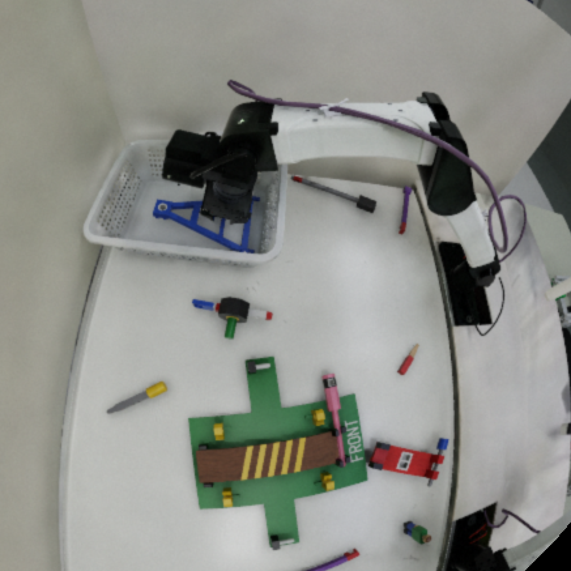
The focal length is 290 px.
[INFO] Euclidean the plank at pixel x=263, y=460–the trestle at pixel x=195, y=218: 17 inches
[INFO] the trestle at pixel x=195, y=218/the plank at pixel x=263, y=460 farther from lens: The trestle
[INFO] the surface at x=456, y=278 distance to camera: 22 inches
[INFO] camera range gap the surface at x=371, y=82 over the surface at x=52, y=293: 3 inches
[INFO] lens-to-surface at x=82, y=30 distance: 11 inches
